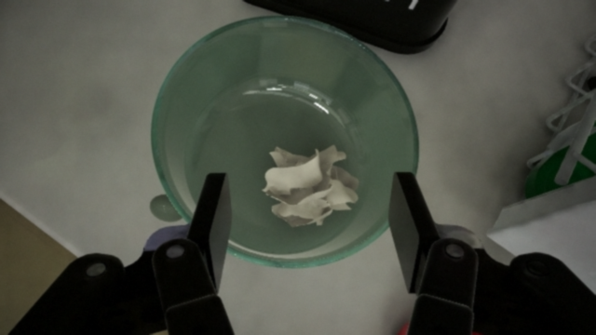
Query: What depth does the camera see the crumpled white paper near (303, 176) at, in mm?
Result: 248 millimeters, roughly.
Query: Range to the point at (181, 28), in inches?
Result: It's 13.0 inches away.
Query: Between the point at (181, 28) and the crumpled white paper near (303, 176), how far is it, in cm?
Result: It's about 16.3 centimeters.
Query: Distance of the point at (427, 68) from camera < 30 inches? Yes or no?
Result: yes
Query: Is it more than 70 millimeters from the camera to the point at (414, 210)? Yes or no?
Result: yes
